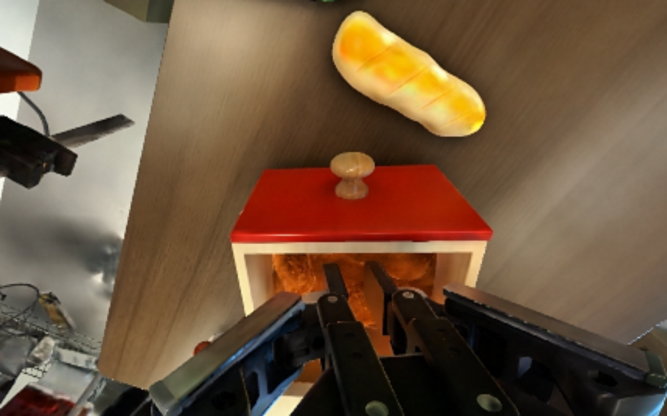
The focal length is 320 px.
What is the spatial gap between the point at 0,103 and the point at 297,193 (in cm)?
121.5

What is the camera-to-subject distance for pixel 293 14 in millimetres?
191

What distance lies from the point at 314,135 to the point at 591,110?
172mm

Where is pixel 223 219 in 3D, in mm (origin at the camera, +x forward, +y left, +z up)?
(247, 89, -10)

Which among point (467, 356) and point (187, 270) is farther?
point (187, 270)

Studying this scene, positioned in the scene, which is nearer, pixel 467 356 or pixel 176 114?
pixel 467 356

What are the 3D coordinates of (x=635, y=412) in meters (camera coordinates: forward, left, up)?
(0.082, -0.073, -0.050)

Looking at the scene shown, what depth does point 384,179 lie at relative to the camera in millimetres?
199

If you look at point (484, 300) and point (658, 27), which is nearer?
point (484, 300)

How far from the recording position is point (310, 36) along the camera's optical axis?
0.20 meters

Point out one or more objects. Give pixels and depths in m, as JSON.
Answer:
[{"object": "wooden box", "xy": [392, 224], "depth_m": 0.148}, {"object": "yellow bread roll toy", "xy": [380, 70], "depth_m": 0.183}]

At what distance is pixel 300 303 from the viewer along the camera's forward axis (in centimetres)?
11.6

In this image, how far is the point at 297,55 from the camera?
0.20 metres

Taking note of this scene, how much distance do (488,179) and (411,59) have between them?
0.10 m

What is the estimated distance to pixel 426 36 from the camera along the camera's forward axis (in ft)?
0.65

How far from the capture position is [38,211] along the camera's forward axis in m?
1.03

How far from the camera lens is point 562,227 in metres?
0.26
